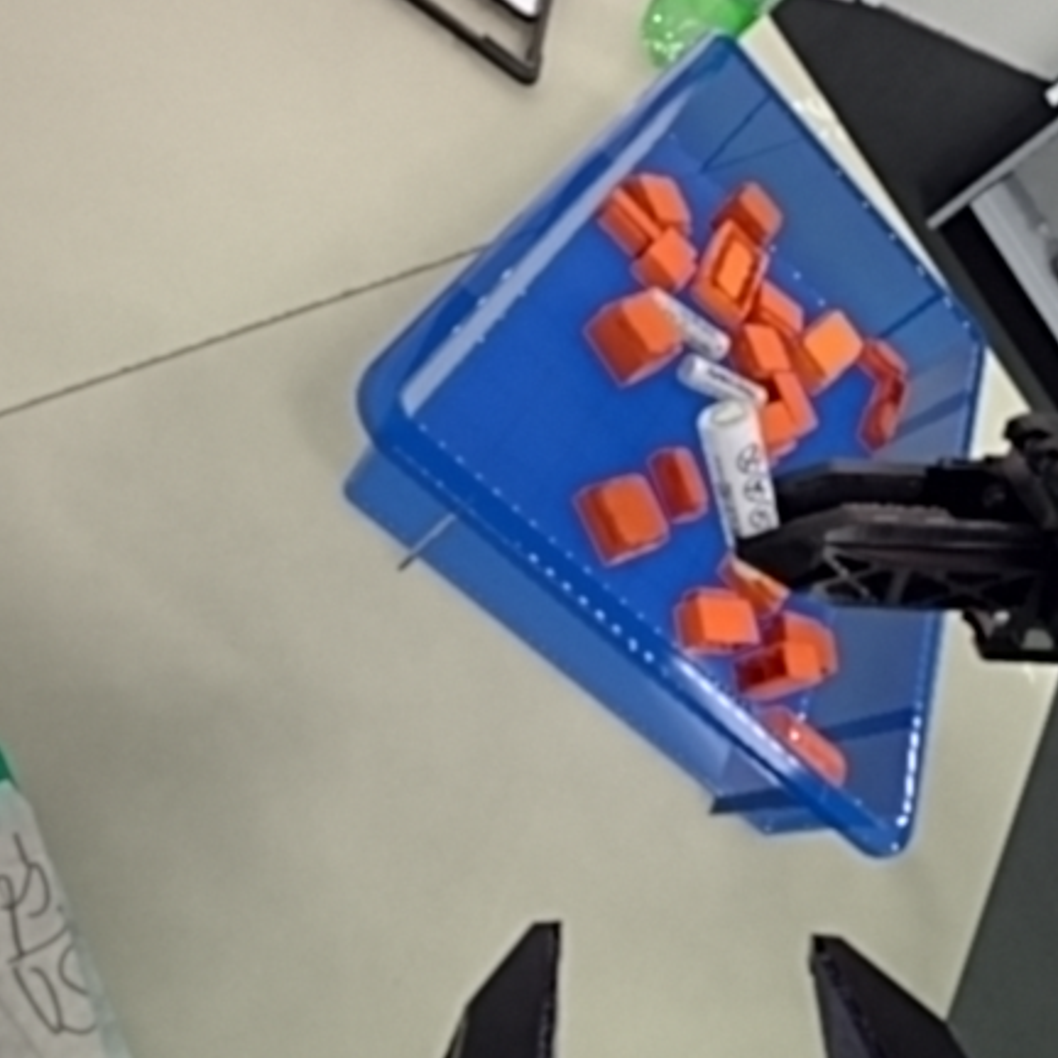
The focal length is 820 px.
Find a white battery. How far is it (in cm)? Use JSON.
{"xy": [750, 495], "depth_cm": 20.9}
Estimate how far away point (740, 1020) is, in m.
0.305
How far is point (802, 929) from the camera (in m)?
0.338
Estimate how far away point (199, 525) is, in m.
0.251
